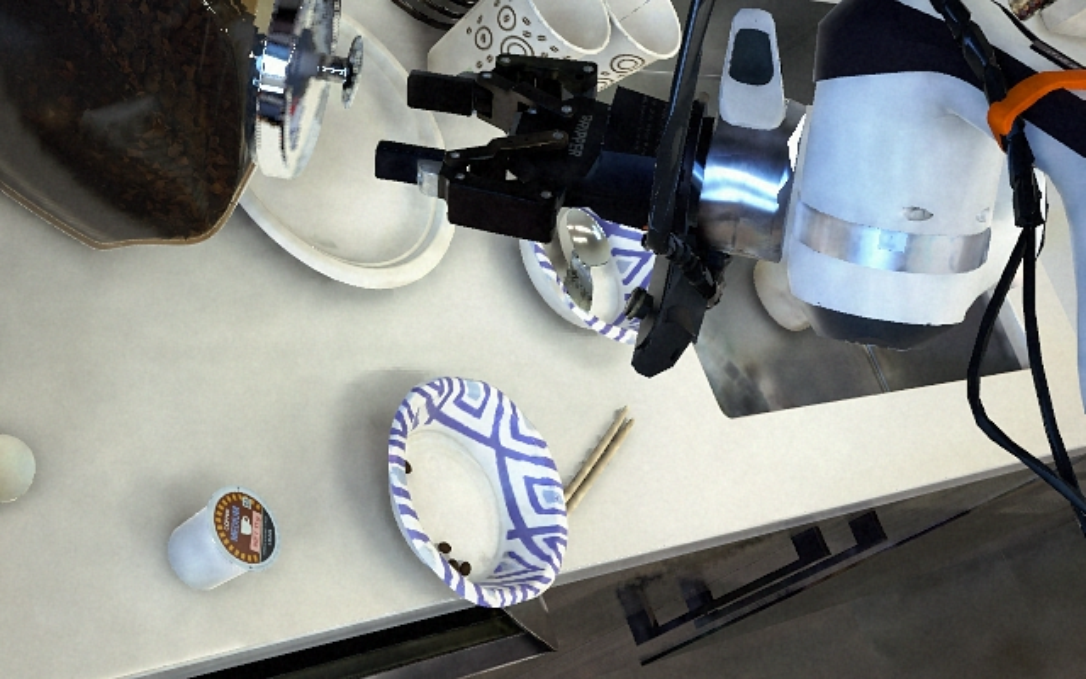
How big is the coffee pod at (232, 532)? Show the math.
Physical size ~ 6.2 cm
Edge pixels: (168, 556), (276, 516)
Size in the image = sqrt((276 - 168)**2 + (556 - 516)**2) = 115 px
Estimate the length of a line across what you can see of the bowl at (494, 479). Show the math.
Physical size ~ 14.8 cm
Edge pixels: (447, 376), (504, 605)
Size in the image = sqrt((504 - 447)**2 + (605 - 376)**2) = 236 px
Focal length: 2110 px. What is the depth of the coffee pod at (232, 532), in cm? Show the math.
Depth = focal length * physical size / size in the image = 2110 * 6.2 / 115 = 113.8 cm
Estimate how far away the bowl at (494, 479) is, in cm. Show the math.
Depth = focal length * physical size / size in the image = 2110 * 14.8 / 236 = 132.3 cm
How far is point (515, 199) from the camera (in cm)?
110.0
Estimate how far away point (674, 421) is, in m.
1.56
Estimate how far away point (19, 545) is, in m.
1.08
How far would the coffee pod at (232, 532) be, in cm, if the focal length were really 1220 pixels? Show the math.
Depth = focal length * physical size / size in the image = 1220 * 6.2 / 115 = 65.8 cm
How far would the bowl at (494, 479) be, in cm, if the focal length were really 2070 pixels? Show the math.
Depth = focal length * physical size / size in the image = 2070 * 14.8 / 236 = 129.8 cm
